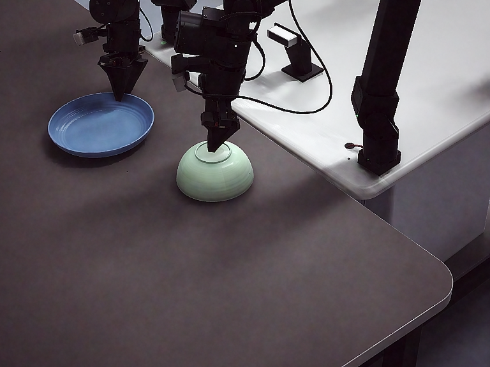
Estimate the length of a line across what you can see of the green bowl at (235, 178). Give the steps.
Physical span: about 13.0 cm
Opposite edges: (177, 171), (253, 171)
Apparent span = 253 - 177 = 76 px
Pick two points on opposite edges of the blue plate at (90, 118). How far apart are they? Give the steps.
Physical span: about 19.5 cm
Opposite edges: (48, 125), (152, 125)
Apparent span = 152 - 48 = 104 px
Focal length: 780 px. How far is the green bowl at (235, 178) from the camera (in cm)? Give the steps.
Depth = focal length * physical span / apparent span = 780 * 13.0 / 76 = 133.4 cm
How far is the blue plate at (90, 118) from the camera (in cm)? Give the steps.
Depth = focal length * physical span / apparent span = 780 * 19.5 / 104 = 146.2 cm
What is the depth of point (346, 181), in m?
1.344
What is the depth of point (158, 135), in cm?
147.0
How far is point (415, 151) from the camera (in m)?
1.396
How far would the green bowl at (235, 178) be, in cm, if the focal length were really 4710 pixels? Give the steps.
Depth = focal length * physical span / apparent span = 4710 * 13.0 / 76 = 805.7 cm
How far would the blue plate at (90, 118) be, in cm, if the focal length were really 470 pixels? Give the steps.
Depth = focal length * physical span / apparent span = 470 * 19.5 / 104 = 88.1 cm
